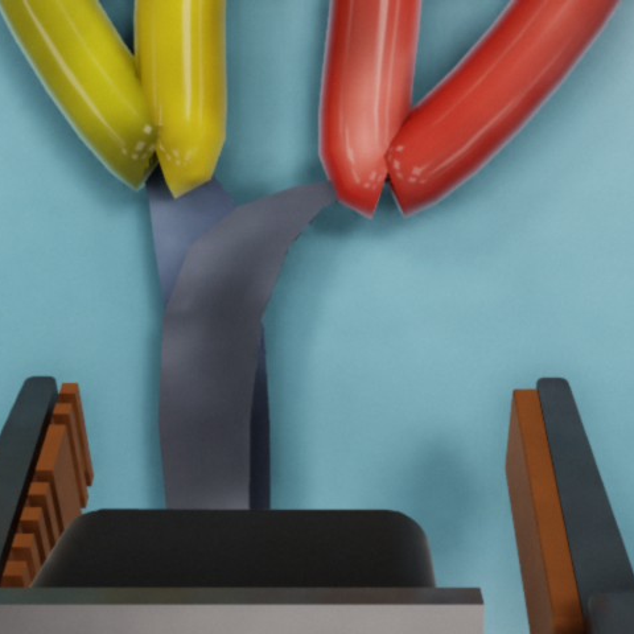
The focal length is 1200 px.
lateral correction for the point at (145, 189) (centimeters) = 2 left
the point at (218, 316) left/right of gripper = left
